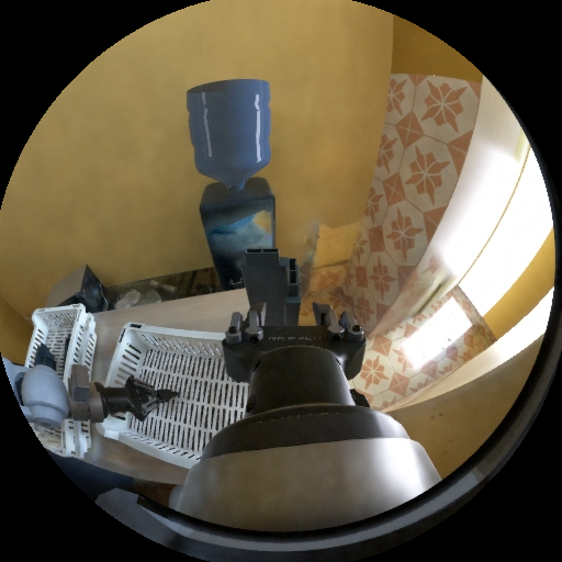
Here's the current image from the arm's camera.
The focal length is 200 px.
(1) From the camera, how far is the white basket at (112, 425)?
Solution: 245 millimetres
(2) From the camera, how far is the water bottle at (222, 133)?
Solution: 424 millimetres
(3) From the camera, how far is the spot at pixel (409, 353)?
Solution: 1150 millimetres
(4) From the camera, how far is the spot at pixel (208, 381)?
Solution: 390 millimetres
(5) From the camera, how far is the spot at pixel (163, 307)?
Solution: 528 millimetres
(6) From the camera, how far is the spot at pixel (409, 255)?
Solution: 764 millimetres
